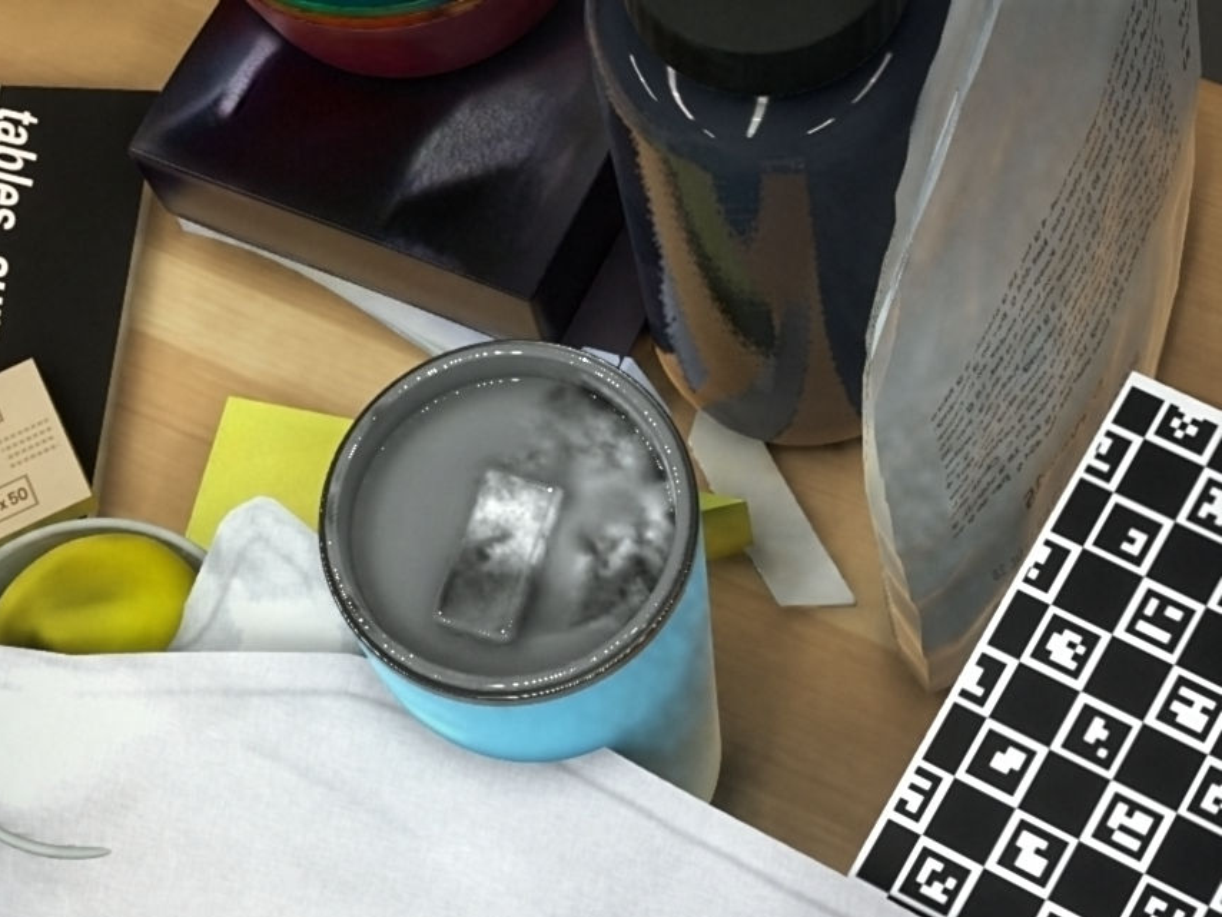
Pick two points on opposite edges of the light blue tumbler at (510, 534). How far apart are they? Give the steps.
Physical size ≈ 9.8 cm
Opposite edges: (494, 340), (529, 762)
Size in pixels = √((529 - 494)² + (762 - 340)²) = 423 px
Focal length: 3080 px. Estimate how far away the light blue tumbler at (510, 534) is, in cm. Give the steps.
Distance = focal length · physical size / size in pixels = 3080 · 9.8 / 423 = 71.4 cm
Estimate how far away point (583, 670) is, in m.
0.681
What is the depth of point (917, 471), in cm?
70.8
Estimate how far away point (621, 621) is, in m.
0.694
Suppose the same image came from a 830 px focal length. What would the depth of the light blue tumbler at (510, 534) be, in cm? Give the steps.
Distance = focal length · physical size / size in pixels = 830 · 9.8 / 423 = 19.2 cm
